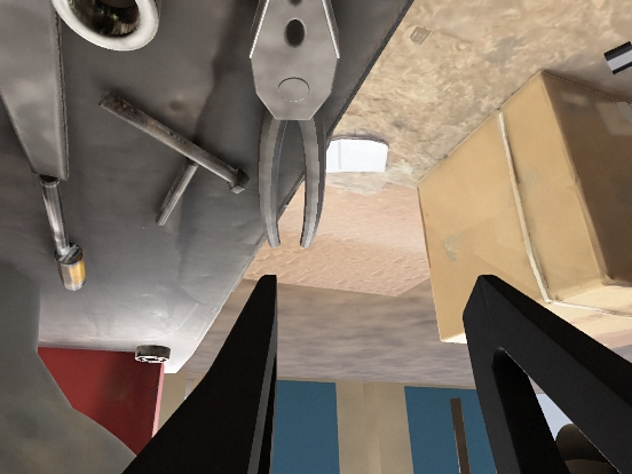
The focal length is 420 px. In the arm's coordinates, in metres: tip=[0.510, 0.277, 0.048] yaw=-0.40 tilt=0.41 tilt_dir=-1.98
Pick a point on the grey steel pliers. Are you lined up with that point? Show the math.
Grey steel pliers: pixel (293, 72)
Going straight down, the gripper lands at: (350, 36)
Offset right in the image ≈ -0.017 m
Offset up in the image ≈ -0.003 m
Image right, in the arm's axes = (cos(yaw), sin(yaw)) = (cos(-0.40), sin(-0.40)) = (0.921, -0.389)
Image up, in the arm's axes = (-sin(yaw), cos(yaw)) = (0.389, 0.921)
Move = offset right × image right + offset up × image up = -0.017 × (0.921, -0.389) + (-0.003) × (0.389, 0.921) = (-0.017, 0.004) m
Target = tip + move = (0.510, 0.277) + (-0.017, 0.004) = (0.493, 0.281) m
Length of the move = √((-0.017)² + 0.004²) = 0.017 m
Lined up (within 0.02 m)? 0.017 < 0.02, so yes
